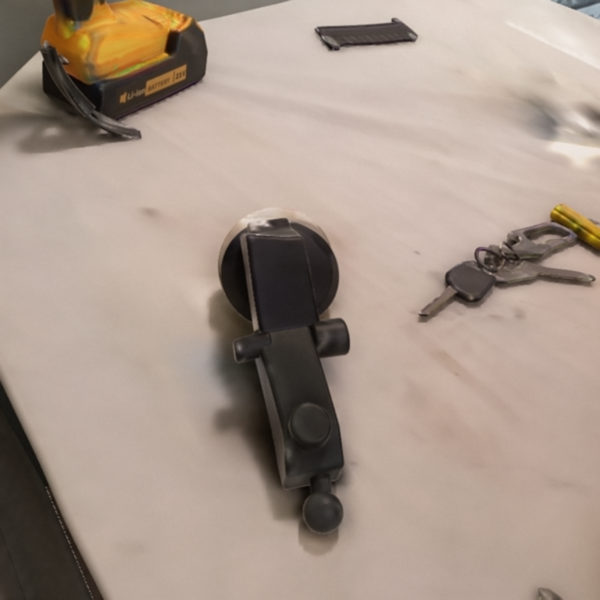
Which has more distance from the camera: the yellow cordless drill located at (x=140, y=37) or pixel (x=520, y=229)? yellow cordless drill located at (x=140, y=37)
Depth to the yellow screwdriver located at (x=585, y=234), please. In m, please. 0.378
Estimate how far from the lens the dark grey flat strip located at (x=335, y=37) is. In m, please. 0.571
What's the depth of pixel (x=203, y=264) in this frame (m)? 0.347
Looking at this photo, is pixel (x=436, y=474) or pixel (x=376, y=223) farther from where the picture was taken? pixel (x=376, y=223)
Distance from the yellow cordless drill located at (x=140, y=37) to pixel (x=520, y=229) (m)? 0.309
